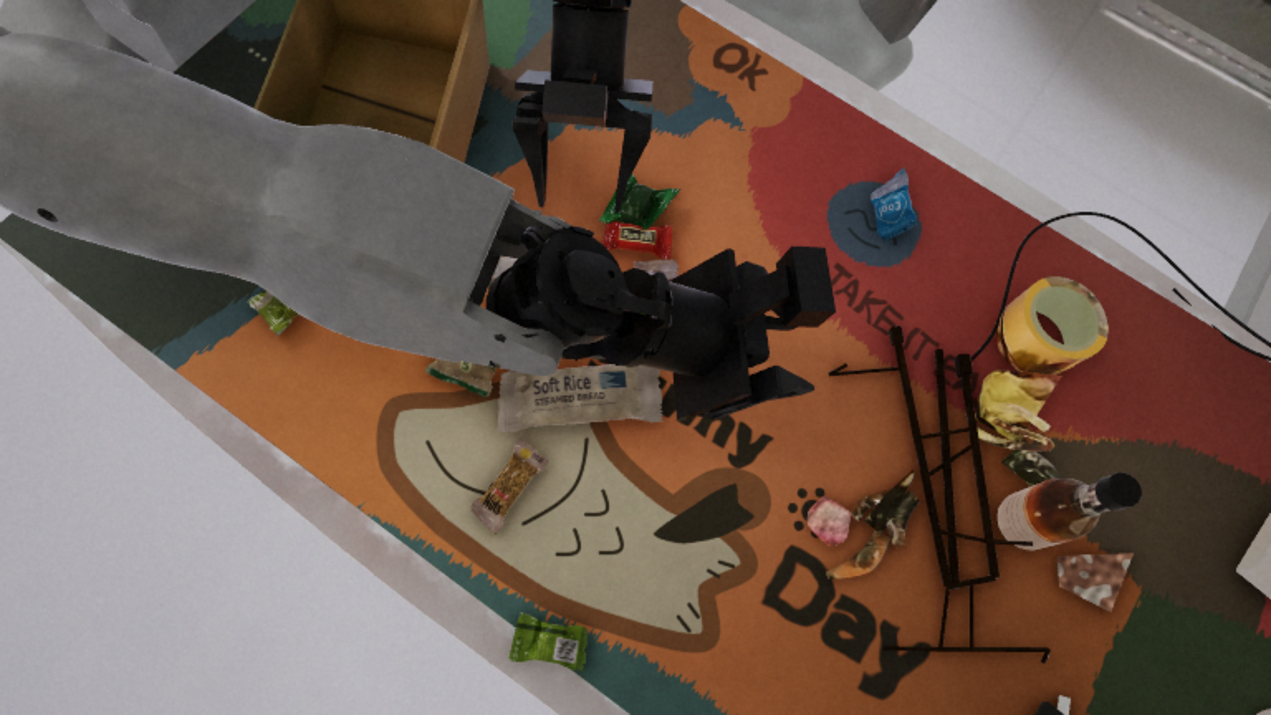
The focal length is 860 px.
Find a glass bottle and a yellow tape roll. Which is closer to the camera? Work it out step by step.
Glass bottle: at (1051, 515), depth ~ 65.1 cm
Yellow tape roll: at (1091, 328), depth ~ 74.5 cm
Compare the depths: 65.1 < 74.5
Closer to the camera: glass bottle
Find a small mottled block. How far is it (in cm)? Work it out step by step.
Pixel: (1088, 575)
Endpoints: (1057, 558), (1121, 582)
Apparent size = sqrt((1121 - 1057)**2 + (582 - 558)**2) = 68 px
Physical size ~ 5.3 cm
Distance = focal length * physical size / apparent size = 860 * 5.3 / 68 = 67.0 cm
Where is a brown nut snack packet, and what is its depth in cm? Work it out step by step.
Pixel: (513, 475)
Endpoints: (481, 522), (535, 448)
Apparent size = sqrt((535 - 481)**2 + (522 - 448)**2) = 92 px
Physical size ~ 7.3 cm
Distance = focal length * physical size / apparent size = 860 * 7.3 / 92 = 68.2 cm
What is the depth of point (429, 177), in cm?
47.5
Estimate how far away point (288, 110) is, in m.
0.75
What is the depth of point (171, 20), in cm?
86.5
